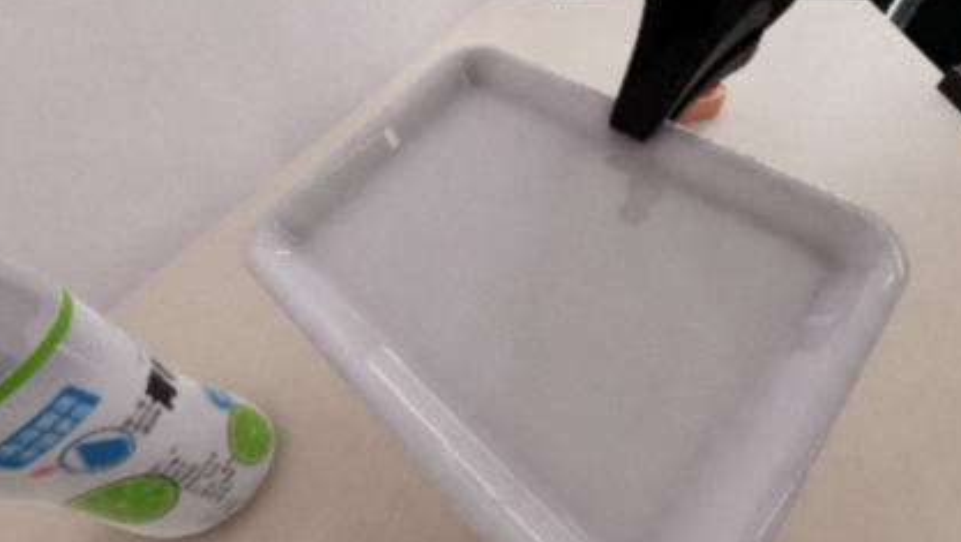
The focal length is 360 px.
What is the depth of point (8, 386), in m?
0.106
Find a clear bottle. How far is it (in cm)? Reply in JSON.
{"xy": [38, 407], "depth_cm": 11.4}
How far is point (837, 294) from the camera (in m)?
0.146
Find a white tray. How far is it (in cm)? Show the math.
Location: (632, 307)
Edges: (274, 198), (806, 476)
Apparent size = sqrt((806 - 274)^2 + (476 - 198)^2) = 600 px
Actual size ≈ 26.0 cm
Distance = focal length * actual size / apparent size = 360 * 26.0 / 600 = 15.6 cm
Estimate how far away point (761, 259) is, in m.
0.164
